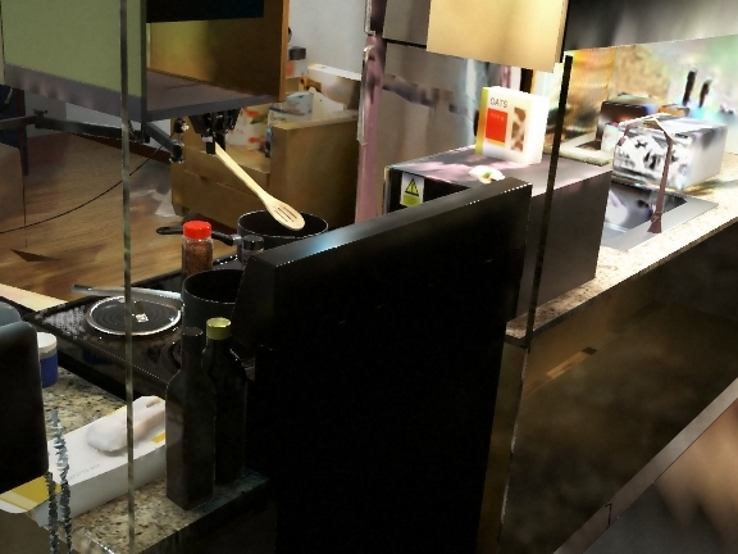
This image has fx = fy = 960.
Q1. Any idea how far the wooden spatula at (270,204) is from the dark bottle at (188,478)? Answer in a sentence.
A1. In the real scene, the wooden spatula at (270,204) and the dark bottle at (188,478) are separated by 70 cm, point to point.

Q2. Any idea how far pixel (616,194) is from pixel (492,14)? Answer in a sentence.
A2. In the real scene, pixel (616,194) and pixel (492,14) are separated by 165 cm, point to point.

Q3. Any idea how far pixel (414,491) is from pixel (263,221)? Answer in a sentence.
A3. In the real scene, pixel (414,491) and pixel (263,221) are separated by 73 cm, point to point.

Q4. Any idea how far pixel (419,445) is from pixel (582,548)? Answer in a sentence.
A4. In the real scene, pixel (419,445) and pixel (582,548) are separated by 109 cm, point to point.

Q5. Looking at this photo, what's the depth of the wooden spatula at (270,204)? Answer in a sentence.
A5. In camera coordinates, the wooden spatula at (270,204) has a depth of 191 cm.

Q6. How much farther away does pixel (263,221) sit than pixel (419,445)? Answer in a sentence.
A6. The depth of pixel (263,221) minus the depth of pixel (419,445) comes out to 35 cm.

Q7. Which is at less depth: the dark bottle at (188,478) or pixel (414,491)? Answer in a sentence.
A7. From the camera's viewpoint, the closer of the dark bottle at (188,478) and pixel (414,491) is the dark bottle at (188,478).

